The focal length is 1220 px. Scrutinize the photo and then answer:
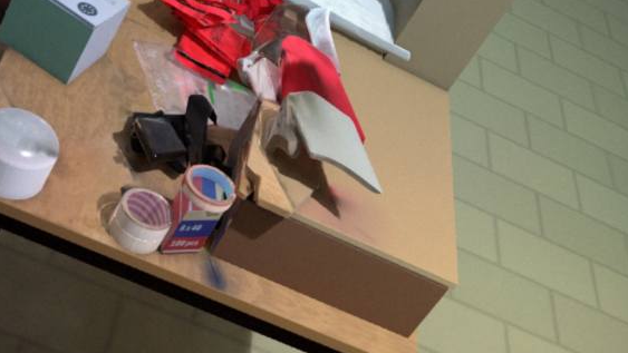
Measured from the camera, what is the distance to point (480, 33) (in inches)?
97.19

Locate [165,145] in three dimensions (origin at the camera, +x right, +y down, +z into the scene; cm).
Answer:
(-25.9, -5.4, 213.1)

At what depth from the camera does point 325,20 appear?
237.9 centimetres

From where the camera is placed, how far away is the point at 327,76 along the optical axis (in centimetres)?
219.0

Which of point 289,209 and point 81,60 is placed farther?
point 81,60

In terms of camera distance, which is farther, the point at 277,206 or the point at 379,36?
the point at 379,36

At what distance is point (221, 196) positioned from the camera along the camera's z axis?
6.641ft

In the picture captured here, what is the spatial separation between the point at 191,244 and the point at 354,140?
322 mm

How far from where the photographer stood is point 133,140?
2.16m

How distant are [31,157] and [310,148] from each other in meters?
0.44

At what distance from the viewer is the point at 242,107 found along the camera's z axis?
2.44 m

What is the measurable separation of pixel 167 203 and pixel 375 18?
729 millimetres

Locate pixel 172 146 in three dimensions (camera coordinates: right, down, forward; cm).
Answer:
(-24.8, -5.3, 214.0)

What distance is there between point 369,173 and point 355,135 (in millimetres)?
90

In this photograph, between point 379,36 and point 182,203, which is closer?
point 182,203

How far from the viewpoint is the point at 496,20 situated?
8.031 feet

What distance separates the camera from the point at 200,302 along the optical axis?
210.2 cm

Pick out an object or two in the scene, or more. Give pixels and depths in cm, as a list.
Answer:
- product box [54,30]: 217.3 cm
- white cylinder [16,166]: 189.7 cm
- white tape roll [141,232]: 196.4 cm
